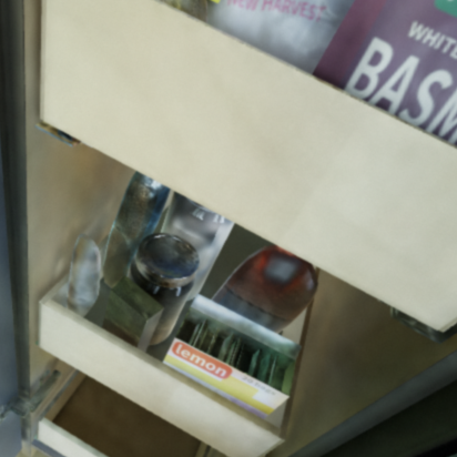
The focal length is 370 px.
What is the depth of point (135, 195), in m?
0.44
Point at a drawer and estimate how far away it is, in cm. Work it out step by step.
Position in the image: (393, 197)
Endpoints: (221, 215), (299, 68)
Size in pixels = √((299 − 221)² + (215 − 68)²) = 166 px
True size ≈ 10.3 cm
Depth = focal length × true size ÷ size in pixels = 370 × 10.3 ÷ 166 = 23.0 cm
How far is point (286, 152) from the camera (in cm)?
22.1
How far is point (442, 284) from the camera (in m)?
0.23
